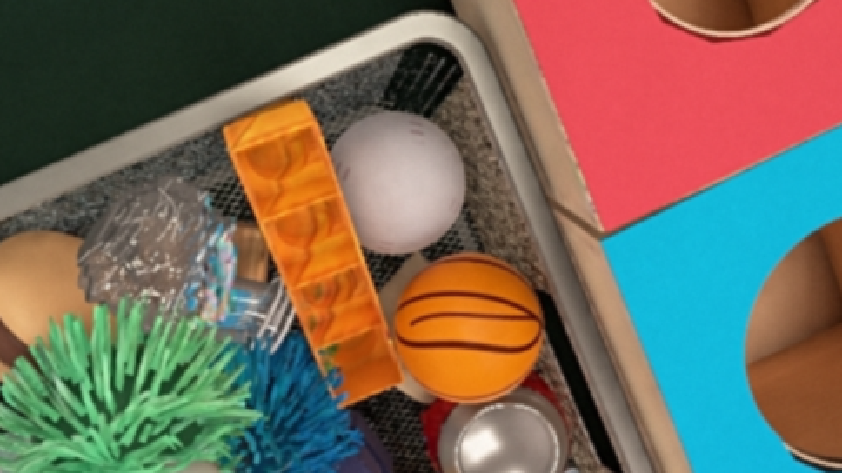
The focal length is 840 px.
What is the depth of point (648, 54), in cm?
22.9
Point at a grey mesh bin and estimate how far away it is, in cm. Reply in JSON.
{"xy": [314, 72], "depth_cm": 29.5}
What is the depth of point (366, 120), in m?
0.335
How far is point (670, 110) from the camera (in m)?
0.232
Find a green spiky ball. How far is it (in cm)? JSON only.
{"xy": [93, 432], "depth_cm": 27.6}
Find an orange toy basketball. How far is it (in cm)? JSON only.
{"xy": [472, 341], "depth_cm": 30.9}
